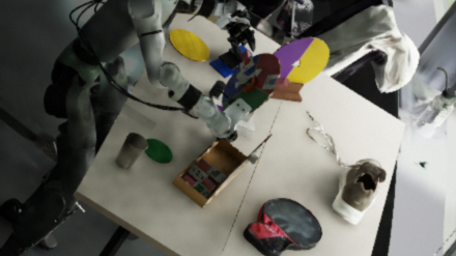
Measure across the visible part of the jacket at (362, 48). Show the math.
Physical size ~ 28.0 cm
Edges: (347, 19), (386, 92)
Apparent size = sqrt((386 - 347)**2 + (92 - 19)**2) = 83 px
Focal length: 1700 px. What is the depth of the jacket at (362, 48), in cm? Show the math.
Distance = focal length * physical size / apparent size = 1700 * 28.0 / 83 = 573.5 cm
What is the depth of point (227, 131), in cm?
451.9
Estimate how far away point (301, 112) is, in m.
4.975
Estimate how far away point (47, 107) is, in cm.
463.0
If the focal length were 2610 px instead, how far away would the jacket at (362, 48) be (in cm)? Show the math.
Distance = focal length * physical size / apparent size = 2610 * 28.0 / 83 = 880.5 cm
